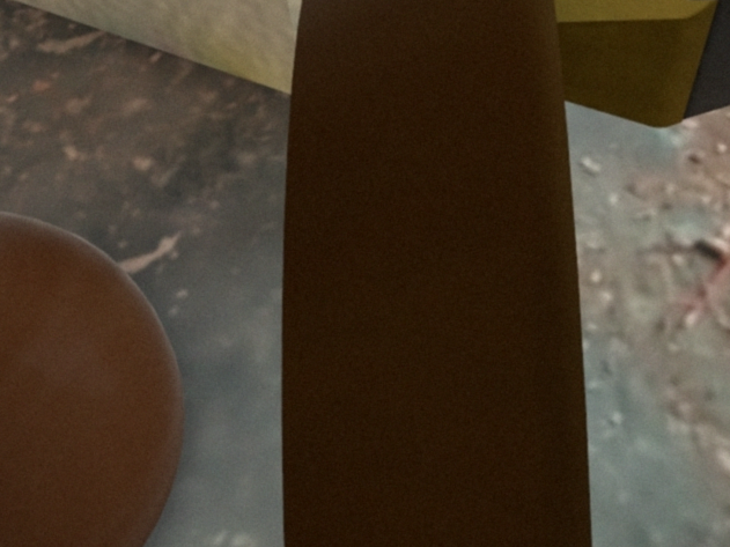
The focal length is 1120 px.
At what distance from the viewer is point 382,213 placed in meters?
0.09

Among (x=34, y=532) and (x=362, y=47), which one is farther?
(x=34, y=532)

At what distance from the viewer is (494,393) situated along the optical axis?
0.271ft

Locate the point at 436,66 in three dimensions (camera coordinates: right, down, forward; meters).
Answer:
(0.006, -0.017, 0.095)

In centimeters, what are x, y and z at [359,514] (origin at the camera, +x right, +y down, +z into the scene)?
(0.0, 1.9, 9.0)

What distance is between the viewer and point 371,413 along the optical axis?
9.0cm

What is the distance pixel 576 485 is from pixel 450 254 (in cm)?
2.0

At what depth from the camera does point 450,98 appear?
0.09 meters

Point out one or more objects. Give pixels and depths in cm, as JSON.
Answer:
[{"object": "wooden dish", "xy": [418, 64], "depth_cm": 9.7}]

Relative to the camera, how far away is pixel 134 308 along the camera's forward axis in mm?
382

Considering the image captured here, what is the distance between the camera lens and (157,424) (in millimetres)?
366

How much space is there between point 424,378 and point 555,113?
0.02 metres

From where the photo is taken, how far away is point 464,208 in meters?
0.09

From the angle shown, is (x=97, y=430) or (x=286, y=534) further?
(x=97, y=430)

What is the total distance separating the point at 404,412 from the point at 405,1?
0.127 ft

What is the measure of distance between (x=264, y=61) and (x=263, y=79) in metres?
0.01

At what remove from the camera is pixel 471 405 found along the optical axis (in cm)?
8.4
